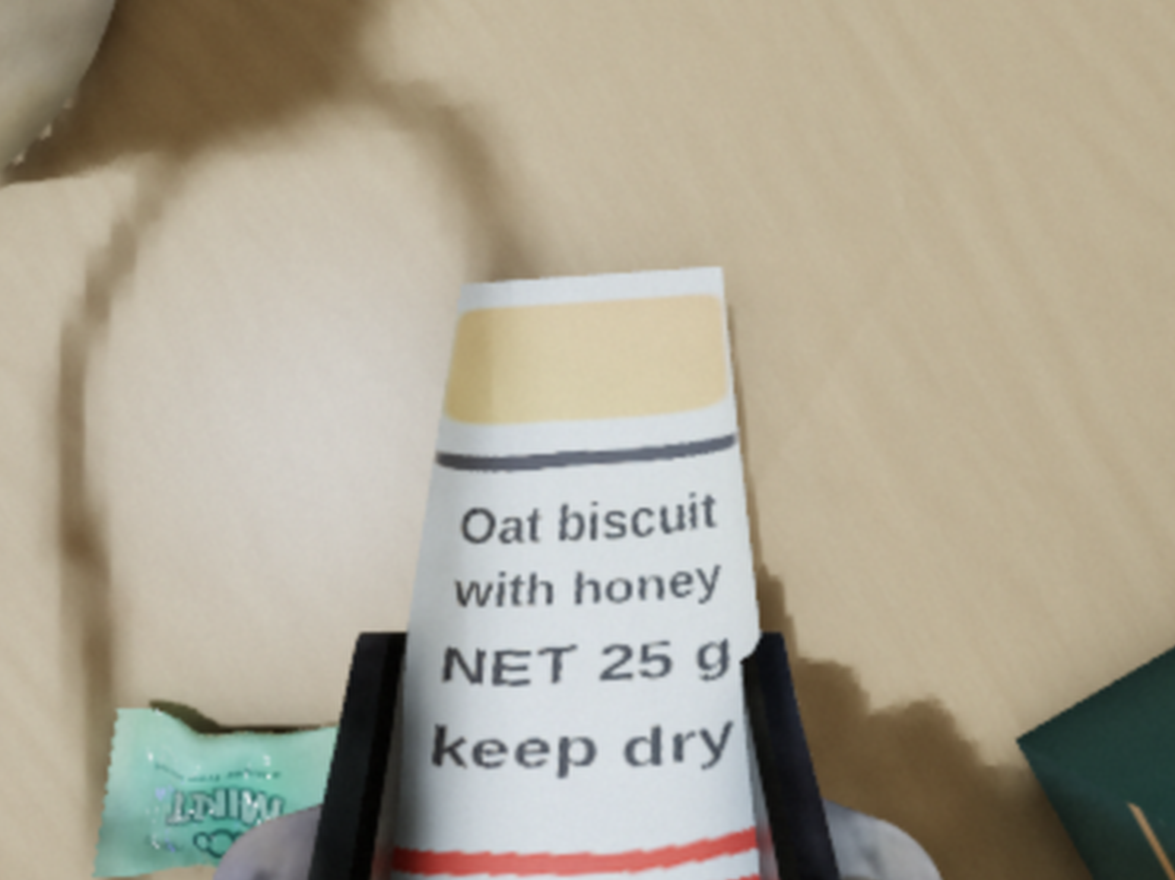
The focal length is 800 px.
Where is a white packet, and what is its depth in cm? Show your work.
Location: (620, 532)
Opposite edges: (407, 640), (758, 621)
Size in pixels = √((758 − 407)² + (640 − 621)²) = 352 px
Actual size ≈ 4.9 cm
Distance = focal length × actual size ÷ size in pixels = 800 × 4.9 ÷ 352 = 11.1 cm
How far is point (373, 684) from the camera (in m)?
0.106
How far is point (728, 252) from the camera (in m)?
0.179
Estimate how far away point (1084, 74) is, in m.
0.179
